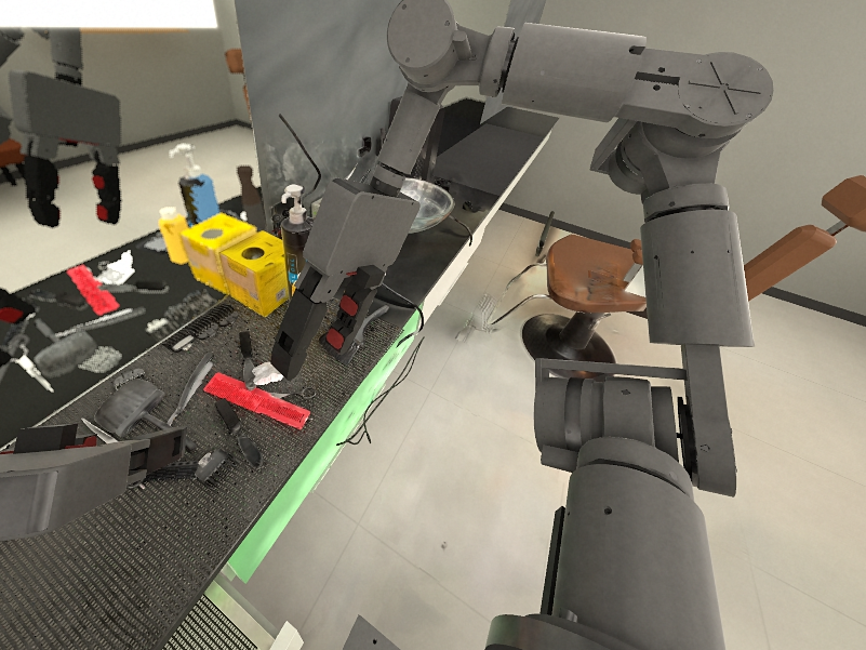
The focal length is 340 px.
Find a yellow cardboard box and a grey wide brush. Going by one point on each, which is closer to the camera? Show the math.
Yellow cardboard box: at (261, 289), depth ≈ 73.9 cm
Grey wide brush: at (138, 401), depth ≈ 58.2 cm
Depths: 58.2 < 73.9
Closer to the camera: grey wide brush
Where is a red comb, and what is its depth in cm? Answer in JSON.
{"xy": [244, 399], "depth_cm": 62.2}
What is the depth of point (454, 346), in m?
2.107
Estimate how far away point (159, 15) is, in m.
0.494
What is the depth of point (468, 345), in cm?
212.4
